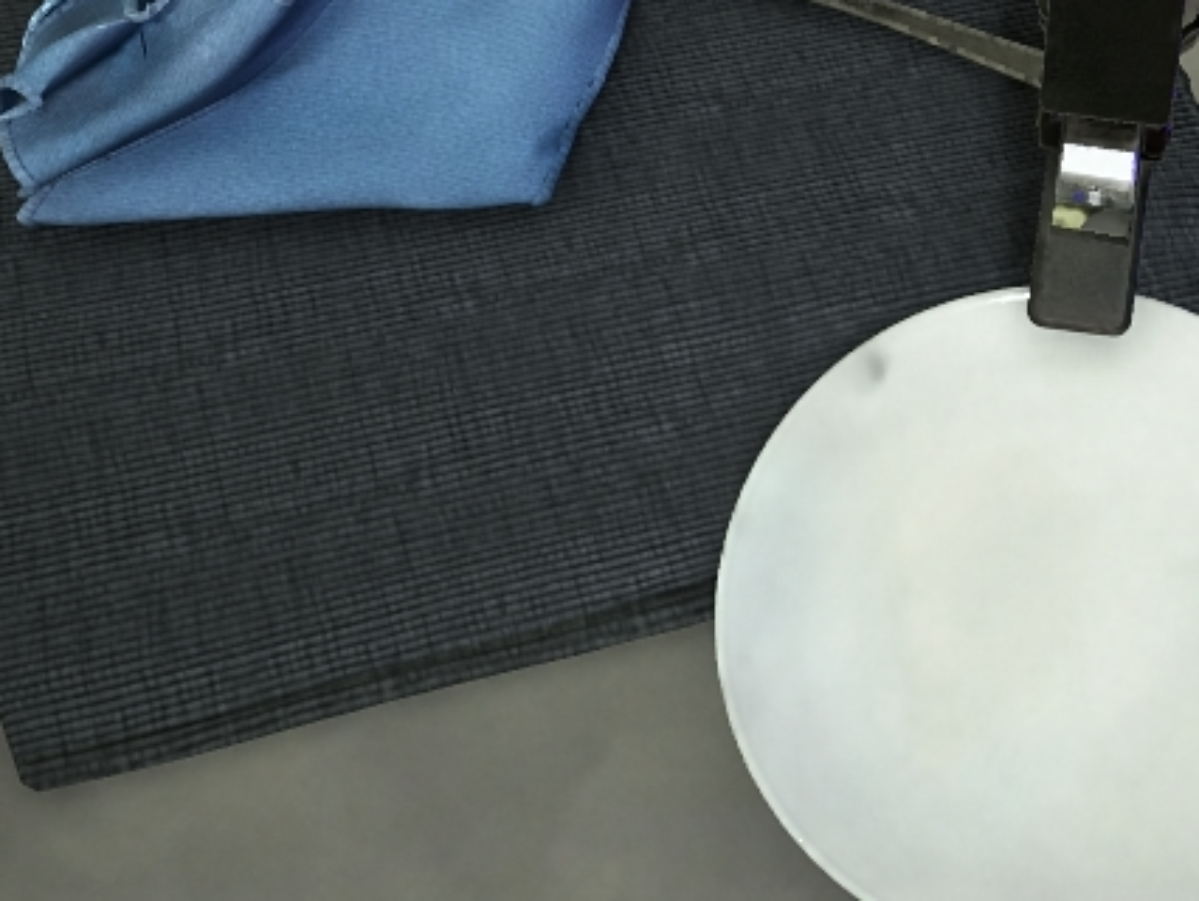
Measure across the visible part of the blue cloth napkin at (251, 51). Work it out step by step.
Real size ≈ 15.1 cm
Edge pixels: (17, 61), (621, 37)
Apparent size = sqrt((621 - 17)^2 + (61 - 37)^2) = 604 px
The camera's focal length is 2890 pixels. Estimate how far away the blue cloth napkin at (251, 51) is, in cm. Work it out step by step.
Distance = focal length * real size / apparent size = 2890 * 15.1 / 604 = 72.2 cm
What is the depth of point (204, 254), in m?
0.74
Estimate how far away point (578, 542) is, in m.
0.68
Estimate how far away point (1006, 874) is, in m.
0.57
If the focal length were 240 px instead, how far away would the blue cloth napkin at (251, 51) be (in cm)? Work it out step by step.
Distance = focal length * real size / apparent size = 240 * 15.1 / 604 = 6.0 cm
